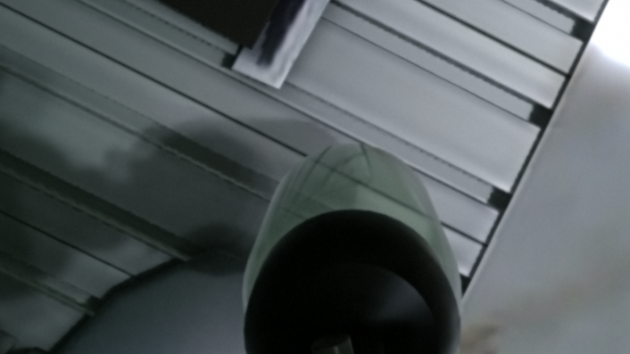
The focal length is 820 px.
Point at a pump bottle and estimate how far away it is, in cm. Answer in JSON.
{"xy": [357, 255], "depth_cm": 21.1}
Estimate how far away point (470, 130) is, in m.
0.393
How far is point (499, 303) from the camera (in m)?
0.394
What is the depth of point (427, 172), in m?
0.407
